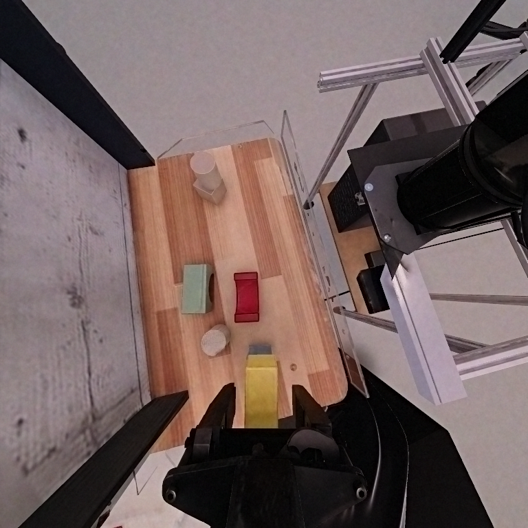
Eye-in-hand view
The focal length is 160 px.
Compute the x-y correction (gripper frame, no approach) needed to point the gripper at the red block at <246, 308>. Answer: Left: 22 millimeters, up: 72 millimeters
How do I reposition the tool tip sideways and up or down so it's aimed at the cylinder at <219, 337>? Answer: Left: 51 millimeters, up: 41 millimeters
How far off is the surface at <446, 490> from the hand's fingertips? Answer: About 347 millimeters
In 3D, how far are the fingertips from the plain wooden block at <207, 194>? Answer: About 239 millimeters
So is the green arch block at <198, 290> left of the fingers, or right of them? Answer: Left
If you want to line up with the surface at <410, 147>, is it a left or a right move? Answer: Right
Which way and how far, horizontally and vertically, to line the fingers up with the surface at <210, 361>? Answer: Left: 70 millimeters, up: 4 millimeters
